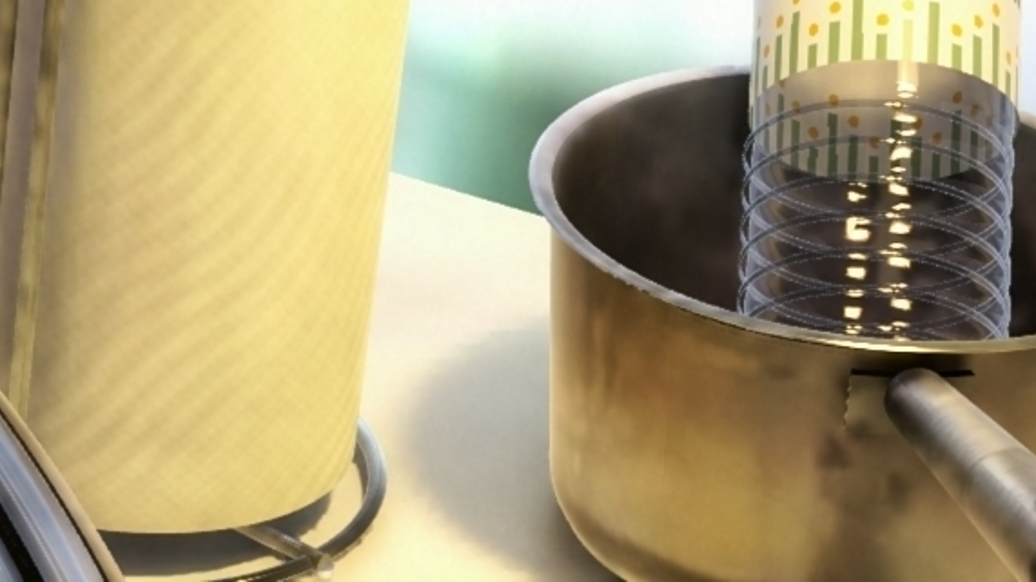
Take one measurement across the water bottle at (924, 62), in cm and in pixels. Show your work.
Real size ≈ 6.4 cm
Edge pixels: (751, 54), (1021, 67)
Apparent size = √((1021 - 751)² + (67 - 54)²) = 270 px
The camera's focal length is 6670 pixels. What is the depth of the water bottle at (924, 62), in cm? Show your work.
Distance from the camera = focal length · real size / apparent size = 6670 · 6.4 / 270 = 158.1 cm
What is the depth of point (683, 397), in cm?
151.0
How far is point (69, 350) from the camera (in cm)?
150.1
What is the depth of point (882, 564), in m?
1.516
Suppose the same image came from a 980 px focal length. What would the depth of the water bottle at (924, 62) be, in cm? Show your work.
Distance from the camera = focal length · real size / apparent size = 980 · 6.4 / 270 = 23.2 cm
